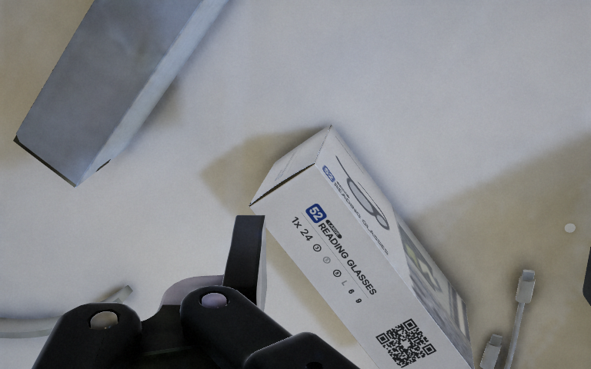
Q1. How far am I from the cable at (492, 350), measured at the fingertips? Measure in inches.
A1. 14.0 in.

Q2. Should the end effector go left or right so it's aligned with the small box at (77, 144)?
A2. Left.

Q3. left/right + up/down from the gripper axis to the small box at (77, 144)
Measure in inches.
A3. Left 6.9 in and down 2.2 in.

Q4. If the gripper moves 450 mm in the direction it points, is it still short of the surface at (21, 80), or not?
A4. No.

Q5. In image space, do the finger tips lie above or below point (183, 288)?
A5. Above.

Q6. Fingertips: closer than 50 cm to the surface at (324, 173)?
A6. Yes.

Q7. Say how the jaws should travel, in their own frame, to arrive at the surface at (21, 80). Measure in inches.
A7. Left 9.7 in, down 1.4 in and forward 12.8 in.

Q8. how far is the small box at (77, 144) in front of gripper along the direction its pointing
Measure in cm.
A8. 23.3 cm.

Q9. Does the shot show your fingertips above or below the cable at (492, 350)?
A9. Above.

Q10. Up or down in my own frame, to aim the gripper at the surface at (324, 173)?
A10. Down.

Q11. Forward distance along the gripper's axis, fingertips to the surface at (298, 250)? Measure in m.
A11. 0.206 m.

